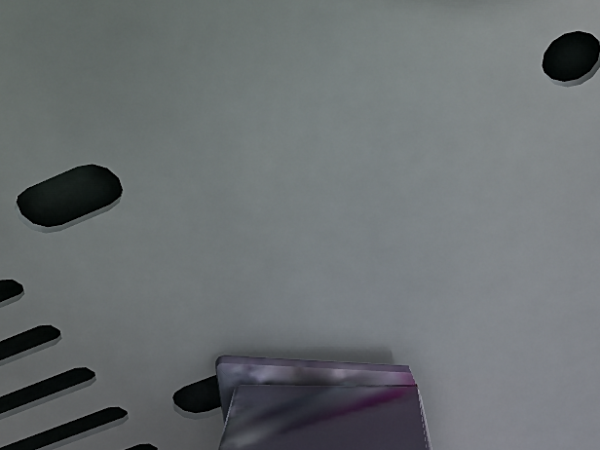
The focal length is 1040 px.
[request] Identify whichever of the spot at pixel <76, 447> and the spot at pixel <197, 134> lies farther from the camera.
[reply] I think the spot at pixel <76, 447>.
[request] Camera distance of the spot at pixel <308, 166>? Give it in centimeters.
[reply] I'd say 8.6 centimeters.
[request] Taking depth into account, what's the distance between the spot at pixel <409, 213> and the spot at pixel <308, 166>? Give it in centimeters.
[reply] Somewhere around 1.0 centimeters.
[request] Please estimate how far the spot at pixel <388, 304> lies from the spot at pixel <599, 181>. Give it in centimeters.
[reply] Around 2.2 centimeters.
[request] Can you tell how far the spot at pixel <388, 304> is from the camera? Give it in centimeters.
[reply] Maybe 9.6 centimeters.
[request] What depth does the camera see the spot at pixel <599, 181> at? Give it in centimeters.
[reply] That's 8.8 centimeters.
[request] the depth at the spot at pixel <474, 282>? Give it in centimeters.
[reply] Approximately 9.4 centimeters.
